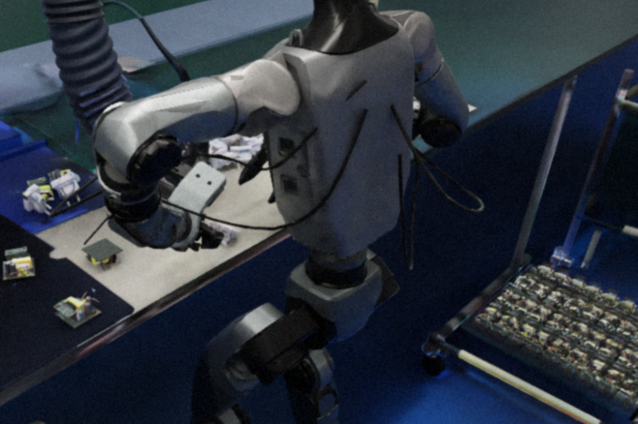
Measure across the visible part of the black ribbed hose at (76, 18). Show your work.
Real size ≈ 8.1 cm
Opposite edges: (48, 25), (102, 12)
Apparent size = √((102 − 48)² + (25 − 12)²) = 56 px
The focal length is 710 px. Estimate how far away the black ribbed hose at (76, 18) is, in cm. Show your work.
Depth = focal length × real size / apparent size = 710 × 8.1 / 56 = 102.7 cm
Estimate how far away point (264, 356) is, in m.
1.042
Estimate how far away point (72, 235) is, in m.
1.134
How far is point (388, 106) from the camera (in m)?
0.908
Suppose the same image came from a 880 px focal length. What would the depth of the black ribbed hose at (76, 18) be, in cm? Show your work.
Depth = focal length × real size / apparent size = 880 × 8.1 / 56 = 127.3 cm
